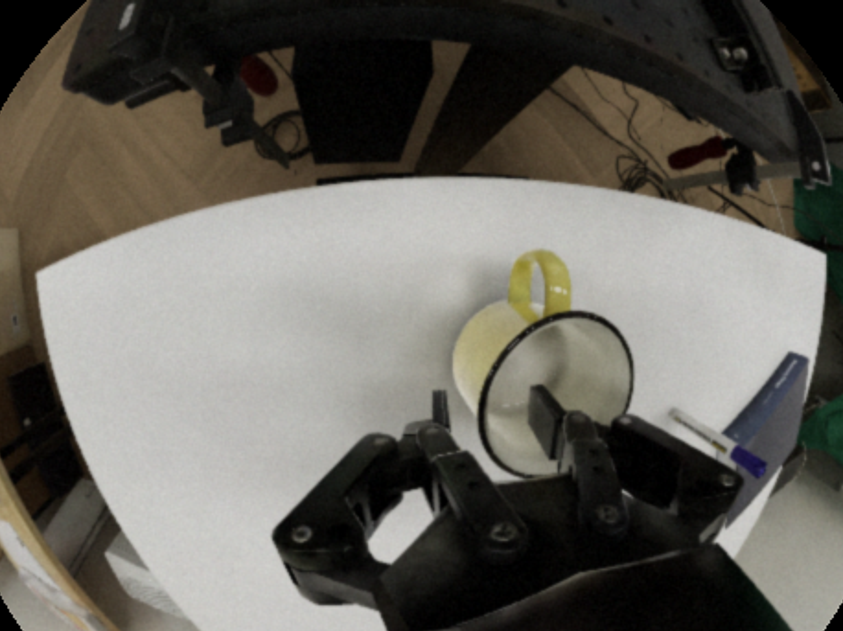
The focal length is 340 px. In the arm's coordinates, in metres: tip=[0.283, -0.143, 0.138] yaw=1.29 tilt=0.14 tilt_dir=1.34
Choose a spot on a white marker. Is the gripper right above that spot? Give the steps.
White marker: at (707, 435)
Spot straight below the gripper: (455, 360)
Gap right in the image: about 0.236 m
Gap up in the image: about -0.082 m
Image right, in the arm's axes = (cos(yaw), sin(yaw)) = (cos(1.29), sin(1.29)) = (0.277, 0.961)
Image up, in the arm's axes = (-sin(yaw), cos(yaw)) = (-0.961, 0.277)
Move = gap right * image right + gap up * image up = 0.236 * (0.277, 0.961) + (-0.082) * (-0.961, 0.277) = (0.144, 0.204) m
New position = tip + move = (0.283, -0.143) + (0.144, 0.204) = (0.427, 0.061) m
Distance to move = sqrt(0.144^2 + 0.204^2) = 0.250 m
Lined up (within 0.02 m)? 0.250 >= 0.02, so no
